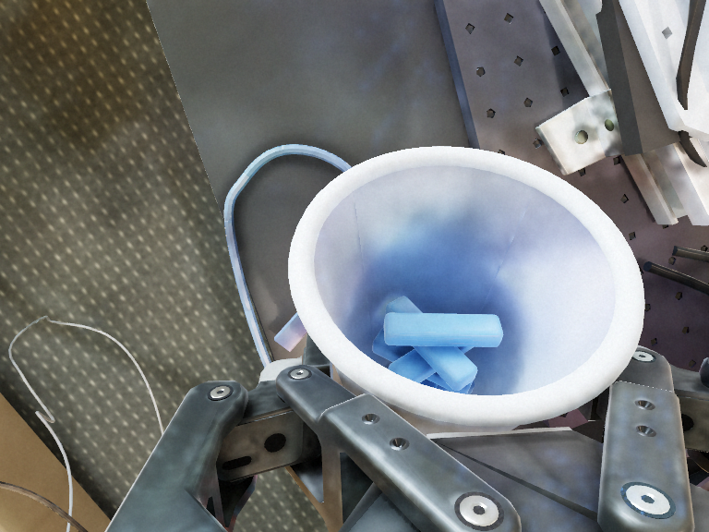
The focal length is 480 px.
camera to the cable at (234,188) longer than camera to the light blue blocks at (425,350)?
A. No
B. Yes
B
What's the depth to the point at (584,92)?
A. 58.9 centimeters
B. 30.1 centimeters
B
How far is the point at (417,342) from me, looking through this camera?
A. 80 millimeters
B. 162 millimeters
B
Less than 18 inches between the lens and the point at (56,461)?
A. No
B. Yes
A
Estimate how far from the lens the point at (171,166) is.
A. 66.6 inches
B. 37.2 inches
B
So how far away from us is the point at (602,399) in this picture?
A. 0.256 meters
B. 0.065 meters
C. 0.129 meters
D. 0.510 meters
C
